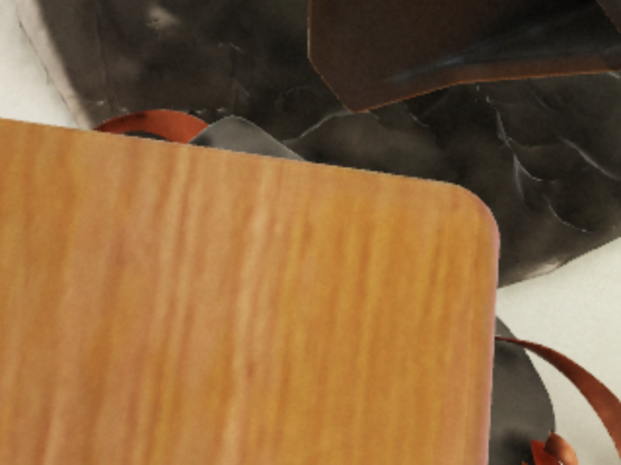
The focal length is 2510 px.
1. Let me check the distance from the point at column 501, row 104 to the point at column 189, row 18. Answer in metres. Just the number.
0.23
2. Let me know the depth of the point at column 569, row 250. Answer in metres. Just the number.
1.66
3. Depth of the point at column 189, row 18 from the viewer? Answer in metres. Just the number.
1.74
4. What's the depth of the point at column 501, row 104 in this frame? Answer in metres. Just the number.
1.69
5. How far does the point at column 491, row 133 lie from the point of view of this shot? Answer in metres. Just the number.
1.64
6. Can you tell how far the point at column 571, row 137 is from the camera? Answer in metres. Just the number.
1.70
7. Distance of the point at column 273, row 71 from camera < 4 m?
yes
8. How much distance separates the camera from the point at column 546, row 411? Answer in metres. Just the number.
1.49
